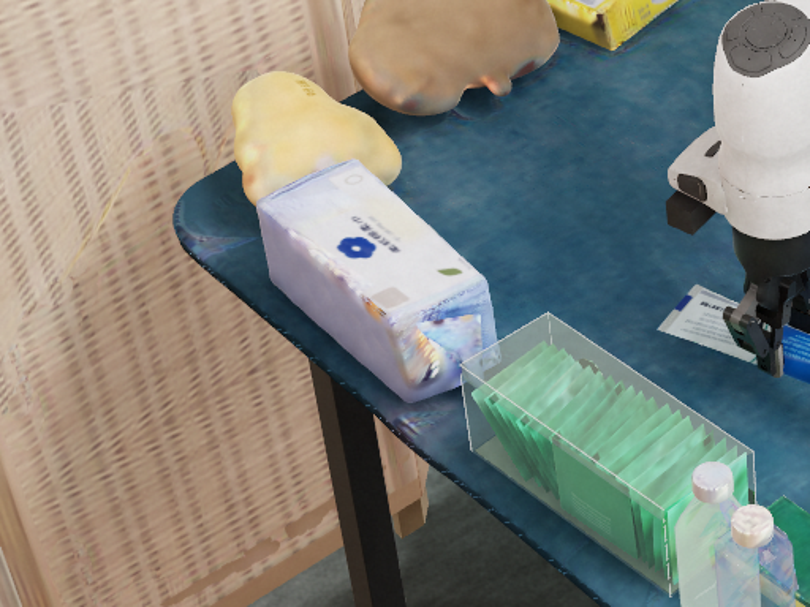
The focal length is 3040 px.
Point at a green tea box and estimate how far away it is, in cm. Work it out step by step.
Pixel: (582, 400)
Edge pixels: (552, 510), (648, 379)
Apparent size = √((648 − 552)² + (510 − 379)²) = 162 px
Real size ≈ 13.6 cm
Depth = focal length × real size / apparent size = 3040 × 13.6 / 162 = 255.2 cm
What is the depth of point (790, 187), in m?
2.36
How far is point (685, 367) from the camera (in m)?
2.62
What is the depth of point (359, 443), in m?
2.99
